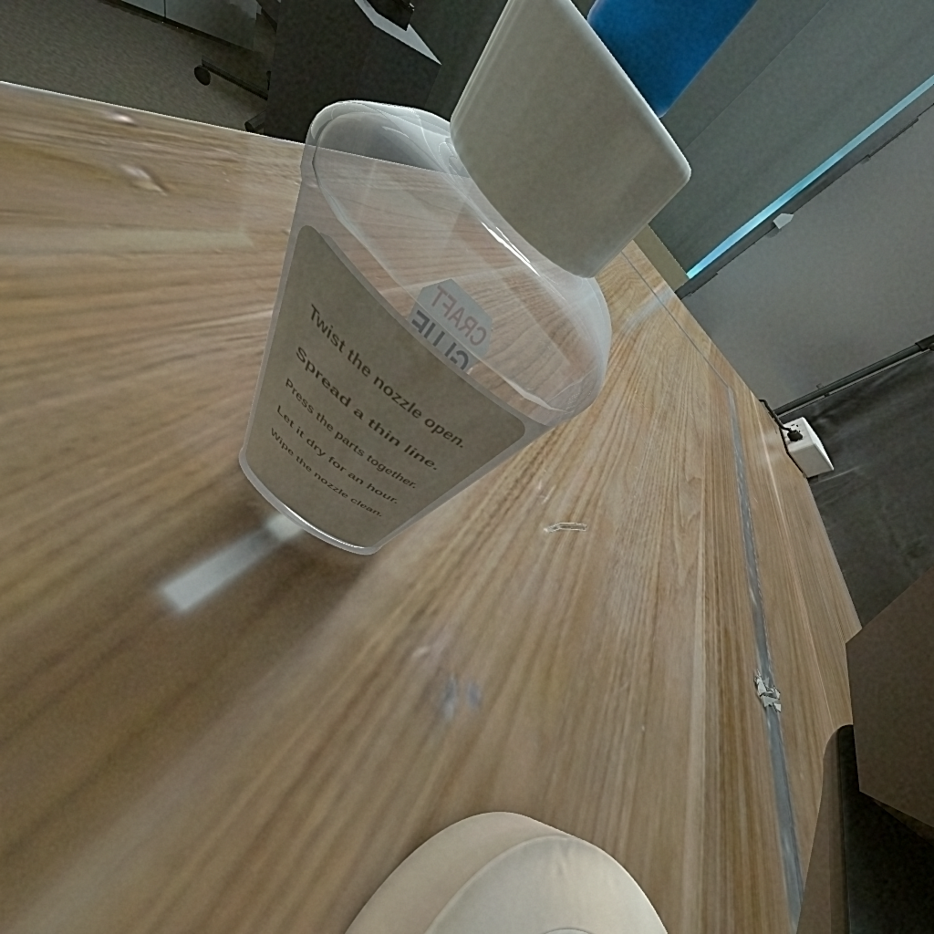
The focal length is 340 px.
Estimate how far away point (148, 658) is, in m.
0.080
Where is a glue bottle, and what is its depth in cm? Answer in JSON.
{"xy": [471, 316], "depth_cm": 4.5}
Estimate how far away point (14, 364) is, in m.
0.089
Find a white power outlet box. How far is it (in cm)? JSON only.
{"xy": [809, 445], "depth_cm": 69.6}
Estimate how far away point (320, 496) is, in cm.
9.2
